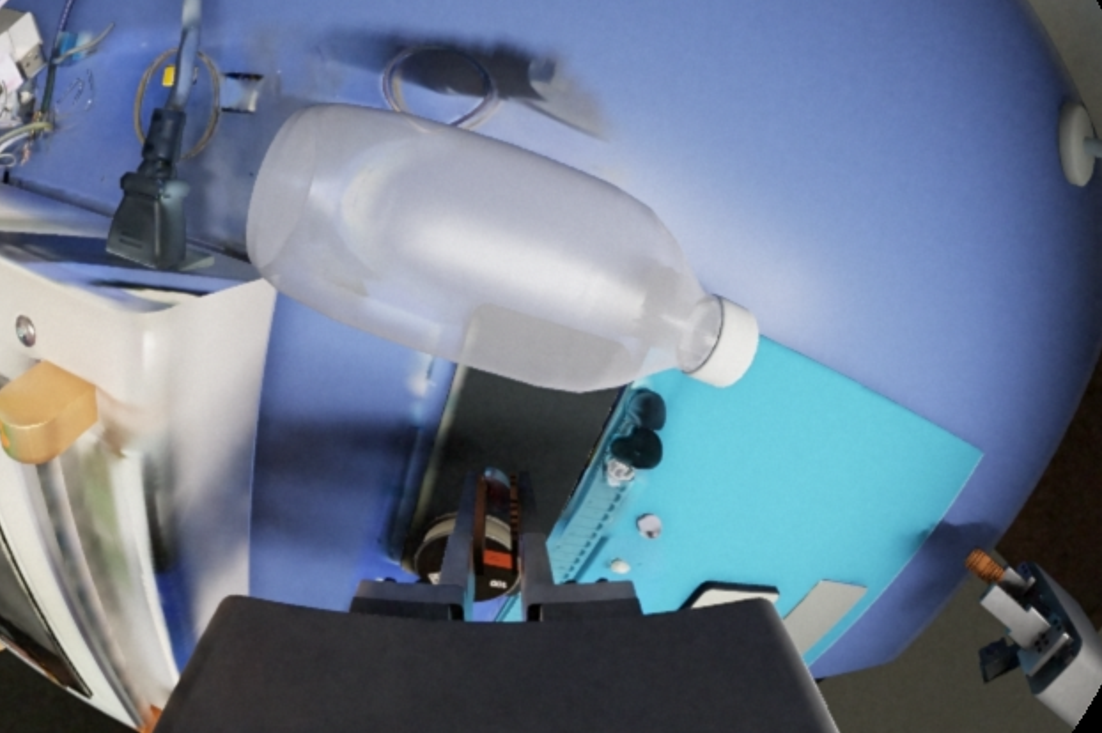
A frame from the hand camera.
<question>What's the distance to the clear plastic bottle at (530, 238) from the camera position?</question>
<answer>11.1 cm</answer>
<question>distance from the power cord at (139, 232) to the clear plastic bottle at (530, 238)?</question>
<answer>11.2 cm</answer>
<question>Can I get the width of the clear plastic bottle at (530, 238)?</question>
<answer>5.9 cm</answer>
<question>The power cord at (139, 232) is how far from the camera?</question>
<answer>10.6 cm</answer>
